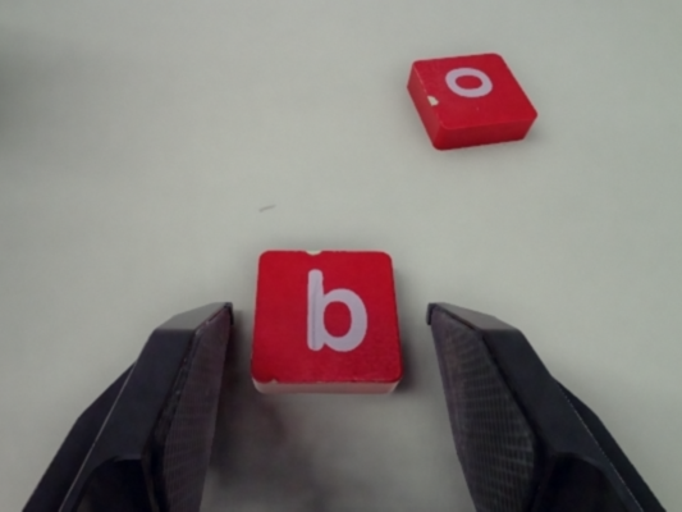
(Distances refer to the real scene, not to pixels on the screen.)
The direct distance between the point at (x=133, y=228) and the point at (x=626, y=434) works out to 12.9 cm.
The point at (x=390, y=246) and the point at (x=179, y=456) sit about 7.6 cm from each other.
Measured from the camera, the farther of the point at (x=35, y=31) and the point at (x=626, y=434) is the point at (x=35, y=31).
